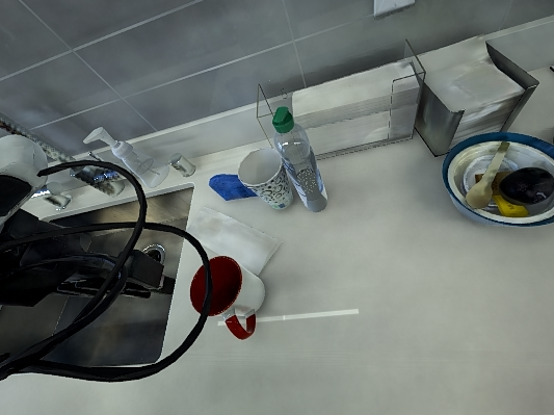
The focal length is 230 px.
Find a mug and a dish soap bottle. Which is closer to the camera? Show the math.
Mug: at (236, 286), depth ≈ 44.8 cm
Dish soap bottle: at (295, 144), depth ≈ 33.3 cm
Compare the depths: 33.3 < 44.8
Closer: dish soap bottle
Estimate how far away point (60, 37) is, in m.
0.417
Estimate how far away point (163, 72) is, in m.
0.481
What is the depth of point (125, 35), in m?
0.421
